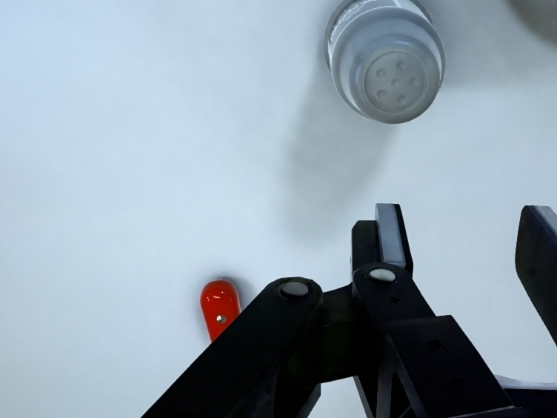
- the spot at pixel (x=110, y=176) distance from lens: 27 cm
- the spot at pixel (x=218, y=115) left/right of gripper: left
- Up or down in image to aim the jaws at the spot at pixel (x=110, y=46): up
- the spot at pixel (x=110, y=176) horizontal offset from tool tip: 14 cm to the left
